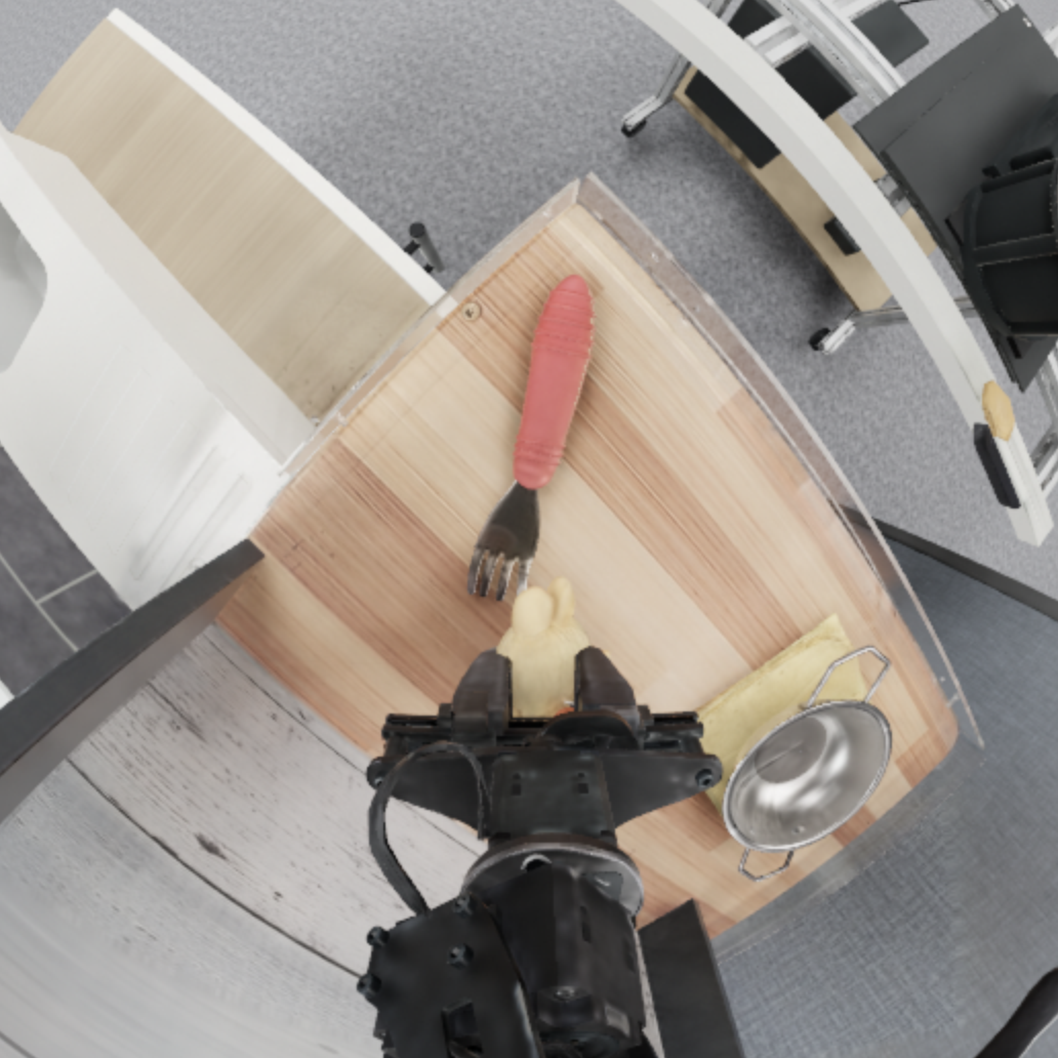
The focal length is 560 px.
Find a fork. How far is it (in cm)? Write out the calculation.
Location: (509, 530)
Edges: (500, 570), (581, 276)
Size in pixels = √((581 - 500)² + (570 - 276)²) = 305 px
True size ≈ 12.4 cm
Distance = focal length · true size / size in pixels = 560 · 12.4 / 305 = 22.8 cm
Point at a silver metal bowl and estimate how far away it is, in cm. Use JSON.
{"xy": [786, 792], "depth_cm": 27.1}
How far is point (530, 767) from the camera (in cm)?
13.6
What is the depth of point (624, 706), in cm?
16.0
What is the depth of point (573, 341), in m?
0.204
